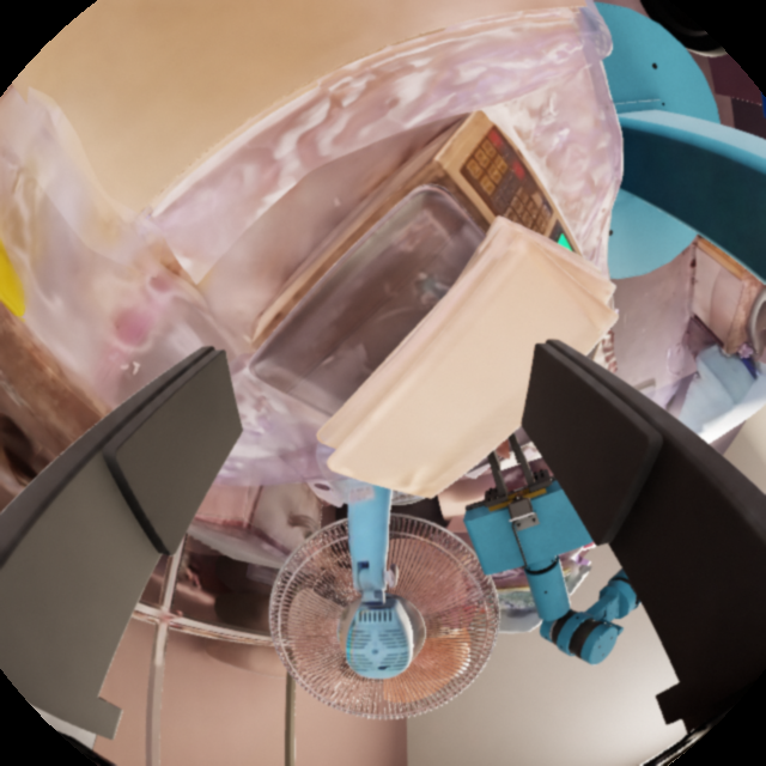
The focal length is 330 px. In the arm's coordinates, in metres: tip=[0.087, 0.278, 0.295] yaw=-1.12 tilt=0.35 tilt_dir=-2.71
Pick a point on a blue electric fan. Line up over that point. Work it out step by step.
Blue electric fan: at (400, 631)
Going straight down, the gripper lands at: (378, 180)
Offset right in the image: about 0.020 m
Offset up in the image: about -0.418 m
Image right, in the arm's axes = (cos(yaw), sin(yaw)) = (cos(-1.12), sin(-1.12)) = (0.436, -0.900)
Image up, in the arm's axes = (-sin(yaw), cos(yaw)) = (0.900, 0.436)
Move = offset right * image right + offset up * image up = 0.020 * (0.436, -0.900) + (-0.418) * (0.900, 0.436) = (-0.367, -0.200) m
New position = tip + move = (0.087, 0.278) + (-0.367, -0.200) = (-0.280, 0.078) m
Distance to move = sqrt((-0.367)^2 + (-0.200)^2) = 0.418 m
Lined up before the move (within 0.02 m)? 0.418 >= 0.02, so no
